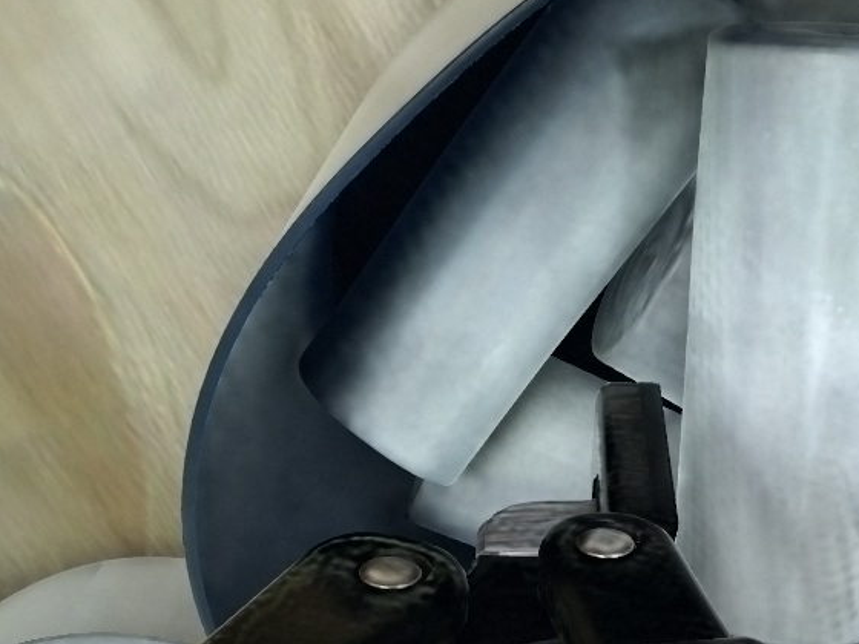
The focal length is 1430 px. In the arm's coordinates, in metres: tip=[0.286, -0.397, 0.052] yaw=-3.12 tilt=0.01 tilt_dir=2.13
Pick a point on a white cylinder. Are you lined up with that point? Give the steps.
White cylinder: pixel (835, 264)
Going straight down, the gripper lands at: (790, 418)
Offset right in the image ≈ 0.003 m
Offset up in the image ≈ 0.021 m
Image right, in the arm's axes = (cos(yaw), sin(yaw)) = (cos(-3.12), sin(-3.12)) = (-1.000, -0.022)
Image up, in the arm's axes = (-sin(yaw), cos(yaw)) = (0.022, -1.000)
Move = offset right × image right + offset up × image up = 0.003 × (-1.000, -0.022) + 0.021 × (0.022, -1.000) = (-0.003, -0.021) m
Target = tip + move = (0.286, -0.397) + (-0.003, -0.021) = (0.283, -0.418) m
Length of the move = √((-0.003)² + (-0.021)²) = 0.021 m
Lined up (within 0.02 m)? 0.021 ≥ 0.02, so no
